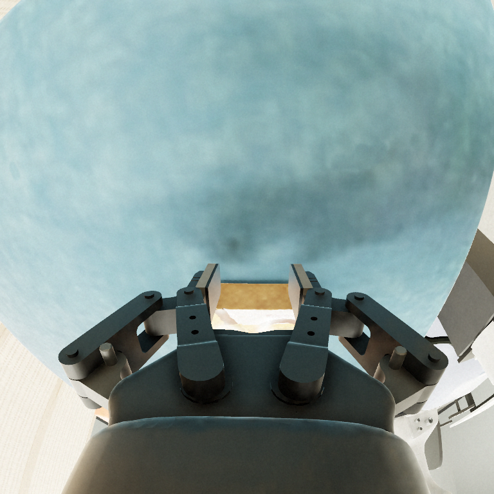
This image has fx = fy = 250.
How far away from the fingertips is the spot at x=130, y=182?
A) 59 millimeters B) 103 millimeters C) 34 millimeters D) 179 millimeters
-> B
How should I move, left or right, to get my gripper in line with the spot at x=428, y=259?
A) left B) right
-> B
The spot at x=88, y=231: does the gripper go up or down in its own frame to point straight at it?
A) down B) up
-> B
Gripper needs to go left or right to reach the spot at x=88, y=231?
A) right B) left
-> B
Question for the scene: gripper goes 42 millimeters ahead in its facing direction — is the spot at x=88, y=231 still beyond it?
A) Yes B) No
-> B
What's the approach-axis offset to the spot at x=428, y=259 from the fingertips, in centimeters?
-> 2.7 centimeters.
